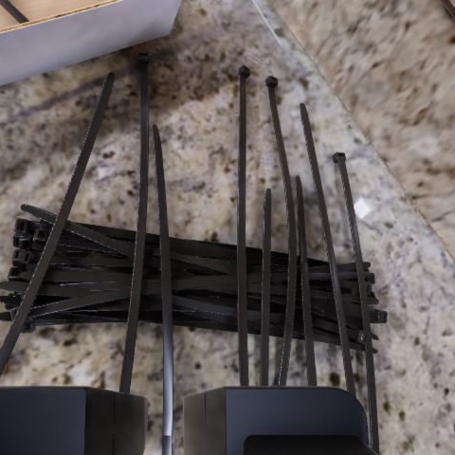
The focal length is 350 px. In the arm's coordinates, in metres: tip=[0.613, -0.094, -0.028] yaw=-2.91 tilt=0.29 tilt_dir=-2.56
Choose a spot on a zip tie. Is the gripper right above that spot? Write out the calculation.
Zip tie: at (170, 414)
Spot straight below the gripper: (147, 388)
Offset right in the picture ≈ 0.010 m
Offset up in the picture ≈ -0.010 m
Picture right, in the arm's axes = (cos(yaw), sin(yaw)) = (cos(-2.91), sin(-2.91)) = (-0.973, -0.230)
Picture up, in the arm's axes = (-sin(yaw), cos(yaw)) = (0.230, -0.973)
Move = offset right × picture right + offset up × picture up = 0.010 × (-0.973, -0.230) + (-0.010) × (0.230, -0.973) = (-0.012, 0.007) m
Target = tip + move = (0.613, -0.094) + (-0.012, 0.007) = (0.601, -0.087) m
Length of the move = √((-0.012)² + 0.007²) = 0.014 m
Lined up (within 0.02 m)? 0.014 < 0.02, so yes
